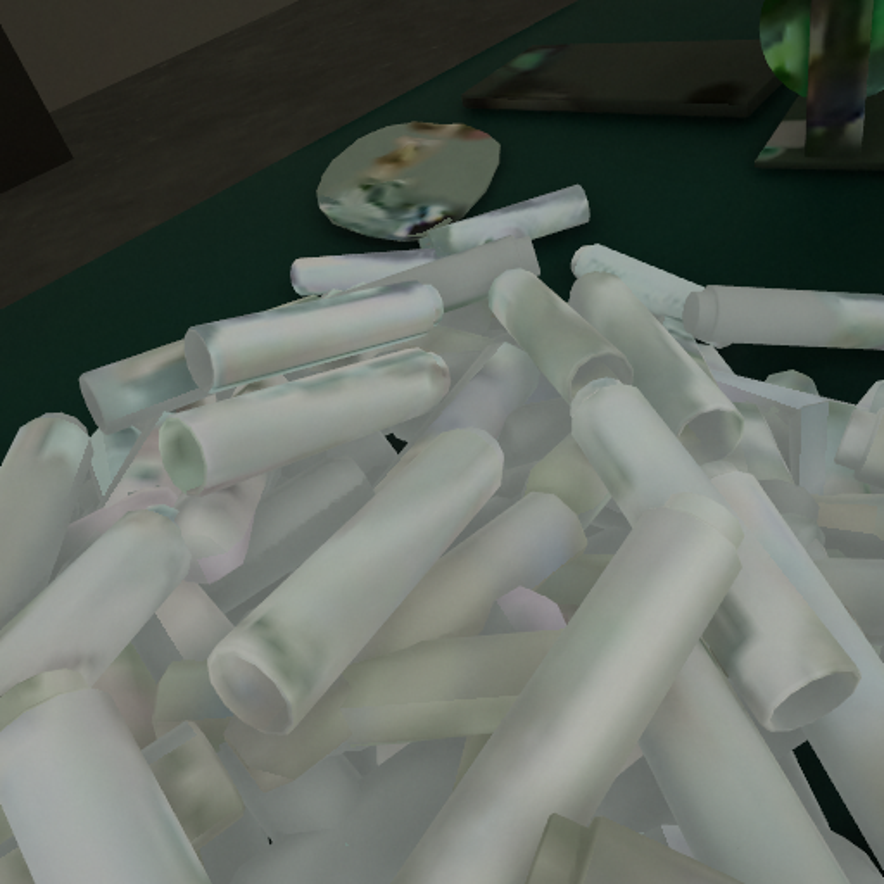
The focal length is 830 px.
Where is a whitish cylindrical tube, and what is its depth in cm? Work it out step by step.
Location: (332, 587)
Endpoints: (328, 540), (395, 607)
Apparent size = √((395 - 328)² + (607 - 540)²) = 95 px
Physical size ≈ 1.7 cm
Depth = focal length · physical size / apparent size = 830 · 1.7 / 95 = 14.9 cm
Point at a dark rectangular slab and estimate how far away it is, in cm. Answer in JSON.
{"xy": [698, 76], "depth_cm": 47.6}
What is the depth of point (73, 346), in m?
0.43
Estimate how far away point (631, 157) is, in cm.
44.2
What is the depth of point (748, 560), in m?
0.14
